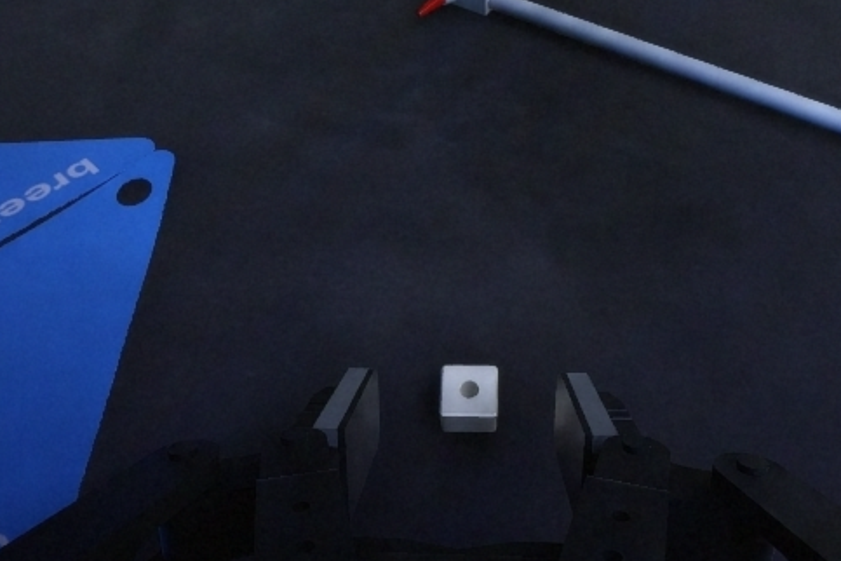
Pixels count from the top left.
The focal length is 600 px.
Input: What about the spot at (234, 236), within 20 centimetres of the jaw tips?
Output: yes
Input: What is the full left/right, up/down, forward/back move of the jaws toward the spot at (178, 432)? In cm, please. Reply in plain English.
Output: About 8.7 centimetres to the left, 1.8 centimetres down and 2.1 centimetres forward.
Input: sideways offset the small white block vs gripper
In cm, please. Reply in plain English.
Output: About 0.4 centimetres to the left.
Input: I want to know the distance between the gripper fingertips and the spot at (33, 187). In cm, please. Reply in plain English.
Output: I estimate 20.7 centimetres.
